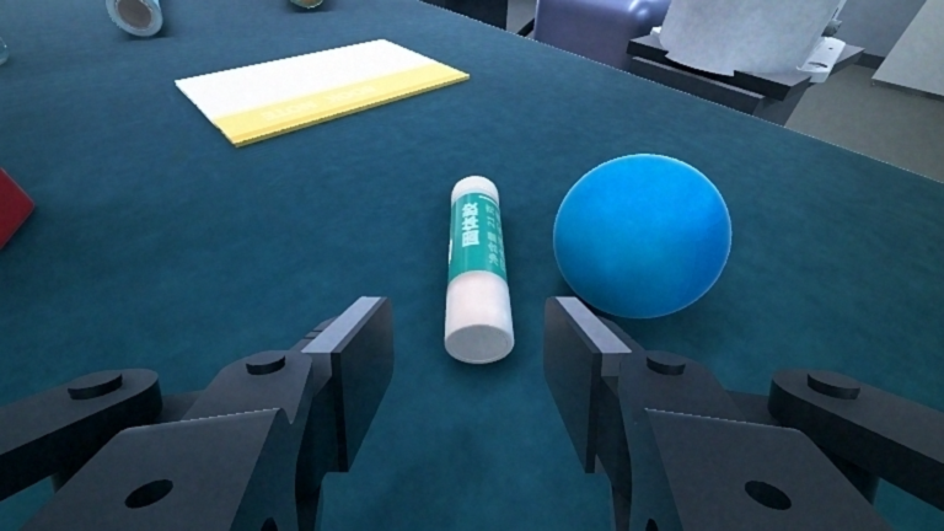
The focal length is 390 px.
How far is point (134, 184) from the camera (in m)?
0.229
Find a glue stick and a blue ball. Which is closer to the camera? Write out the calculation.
Glue stick: at (479, 246), depth ≈ 15.9 cm
Blue ball: at (648, 259), depth ≈ 12.5 cm
Comparison: 12.5 < 15.9
Closer: blue ball
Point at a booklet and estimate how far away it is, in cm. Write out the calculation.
Pixel: (327, 95)
Opposite edges: (204, 114), (447, 65)
Apparent size = √((447 − 204)² + (114 − 65)²) = 248 px
Actual size ≈ 21.3 cm
Depth = focal length × actual size ÷ apparent size = 390 × 21.3 ÷ 248 = 33.5 cm
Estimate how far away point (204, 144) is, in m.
0.266
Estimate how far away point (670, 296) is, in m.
0.132
